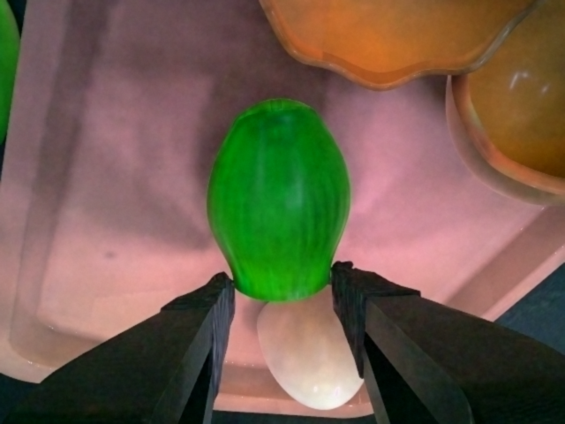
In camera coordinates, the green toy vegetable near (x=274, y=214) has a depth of 0.117 m.
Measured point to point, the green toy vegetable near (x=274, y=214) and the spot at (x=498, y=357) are 0.054 m apart.
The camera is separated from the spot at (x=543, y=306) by 0.198 m.
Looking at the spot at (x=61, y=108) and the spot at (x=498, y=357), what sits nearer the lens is the spot at (x=498, y=357).
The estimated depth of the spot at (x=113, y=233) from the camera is 0.146 m.
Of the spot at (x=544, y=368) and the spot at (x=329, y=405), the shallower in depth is the spot at (x=544, y=368).
